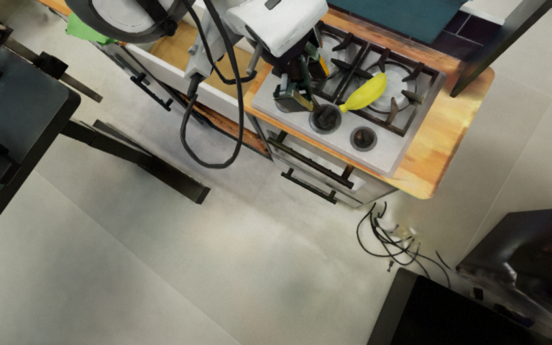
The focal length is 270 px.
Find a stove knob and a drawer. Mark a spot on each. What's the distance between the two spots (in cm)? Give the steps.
Stove knob: at (322, 118), depth ~ 48.7 cm
Drawer: at (278, 162), depth ~ 95.8 cm
Difference in the image plane ~ 9.5 cm
Depth difference = 95.8 - 48.7 = 47.1 cm
Straight-line distance = sqrt(difference in the image plane**2 + depth difference**2) = sqrt(9.5**2 + 47.1**2) = 48.0 cm
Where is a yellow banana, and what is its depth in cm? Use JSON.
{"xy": [357, 100], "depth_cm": 46.3}
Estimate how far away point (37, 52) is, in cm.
139.5
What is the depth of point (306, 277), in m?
1.010
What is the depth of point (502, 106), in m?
1.049
